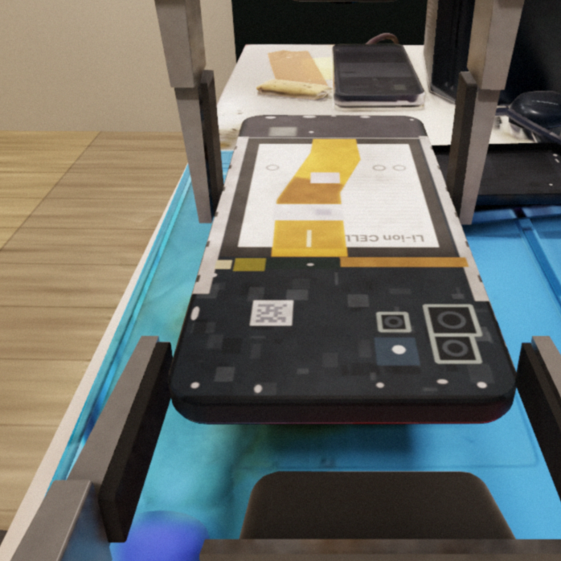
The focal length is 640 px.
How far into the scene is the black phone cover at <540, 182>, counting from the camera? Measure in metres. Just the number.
0.39
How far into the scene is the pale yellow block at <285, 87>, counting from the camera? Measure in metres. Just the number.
0.59
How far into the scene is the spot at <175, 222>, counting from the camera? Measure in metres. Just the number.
0.40
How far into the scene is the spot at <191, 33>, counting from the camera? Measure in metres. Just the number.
0.17
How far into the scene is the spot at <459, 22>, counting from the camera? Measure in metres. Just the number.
0.53
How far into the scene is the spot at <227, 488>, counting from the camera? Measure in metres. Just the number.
0.24
